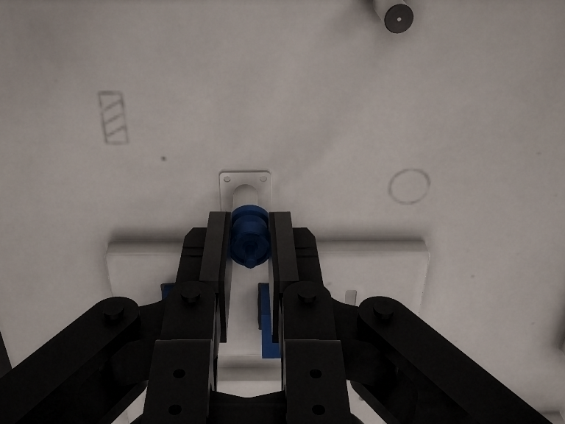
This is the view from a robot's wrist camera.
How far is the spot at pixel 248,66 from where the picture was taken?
It's about 18.6 cm away.
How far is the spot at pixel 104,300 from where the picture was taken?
It's about 14.6 cm away.
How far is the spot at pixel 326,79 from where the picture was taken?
It's about 18.9 cm away.
